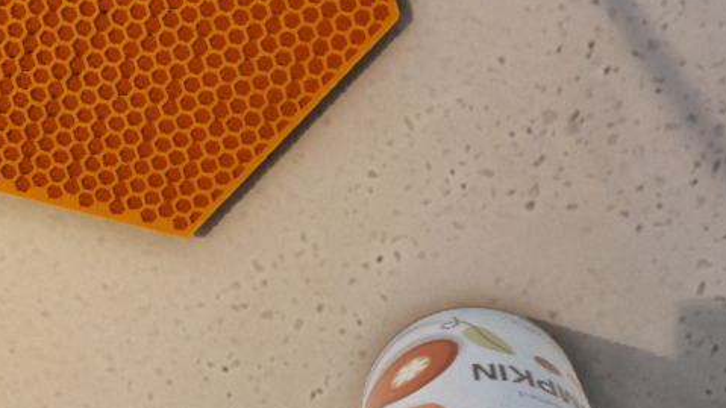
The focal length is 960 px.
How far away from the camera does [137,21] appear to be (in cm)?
29.4

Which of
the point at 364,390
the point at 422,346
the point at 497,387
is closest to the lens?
the point at 497,387

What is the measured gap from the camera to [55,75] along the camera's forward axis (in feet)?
0.985

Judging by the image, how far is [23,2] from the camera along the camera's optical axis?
29.4 cm

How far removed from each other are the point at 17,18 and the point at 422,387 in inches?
6.65

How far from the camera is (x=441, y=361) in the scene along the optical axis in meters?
0.274

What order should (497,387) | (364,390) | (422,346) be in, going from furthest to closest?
(364,390) > (422,346) > (497,387)

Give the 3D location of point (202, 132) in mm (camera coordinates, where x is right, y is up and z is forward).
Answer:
(-50, 22, 303)

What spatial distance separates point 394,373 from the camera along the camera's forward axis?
286mm

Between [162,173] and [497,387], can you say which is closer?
[497,387]

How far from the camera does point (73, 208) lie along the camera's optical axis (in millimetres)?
307

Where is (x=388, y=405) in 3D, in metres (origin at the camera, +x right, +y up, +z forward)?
(0.007, -0.056, 0.268)

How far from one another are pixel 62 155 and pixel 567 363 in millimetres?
173

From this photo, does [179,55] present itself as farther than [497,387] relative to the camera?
Yes

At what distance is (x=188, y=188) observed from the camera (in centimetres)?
30.8

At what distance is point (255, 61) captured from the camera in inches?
11.61

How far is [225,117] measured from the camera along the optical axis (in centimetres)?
30.0

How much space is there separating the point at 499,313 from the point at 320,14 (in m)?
0.110

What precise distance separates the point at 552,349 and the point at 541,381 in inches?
1.57

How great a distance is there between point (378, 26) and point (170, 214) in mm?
89

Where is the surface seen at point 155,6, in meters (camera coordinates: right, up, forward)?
(-0.063, 0.060, 0.296)

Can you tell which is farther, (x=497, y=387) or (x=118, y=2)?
(x=118, y=2)

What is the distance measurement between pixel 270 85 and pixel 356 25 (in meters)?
0.032
